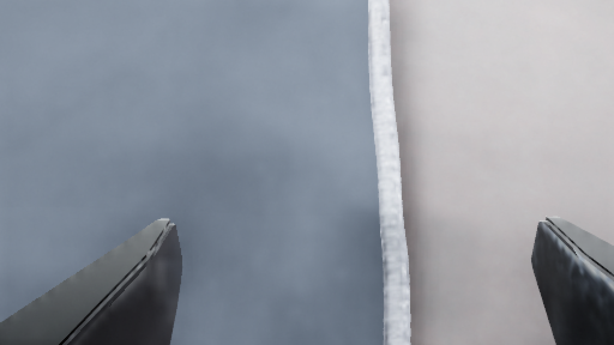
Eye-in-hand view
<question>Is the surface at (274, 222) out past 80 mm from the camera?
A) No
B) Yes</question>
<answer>B</answer>
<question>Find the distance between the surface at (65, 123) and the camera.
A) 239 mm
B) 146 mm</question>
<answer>B</answer>
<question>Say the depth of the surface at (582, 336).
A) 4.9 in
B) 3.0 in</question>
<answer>B</answer>
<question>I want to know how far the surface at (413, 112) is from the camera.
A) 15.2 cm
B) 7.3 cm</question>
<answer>A</answer>
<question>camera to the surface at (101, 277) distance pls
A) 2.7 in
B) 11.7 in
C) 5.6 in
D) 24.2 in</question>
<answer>A</answer>
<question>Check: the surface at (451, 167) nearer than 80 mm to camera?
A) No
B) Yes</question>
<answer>A</answer>
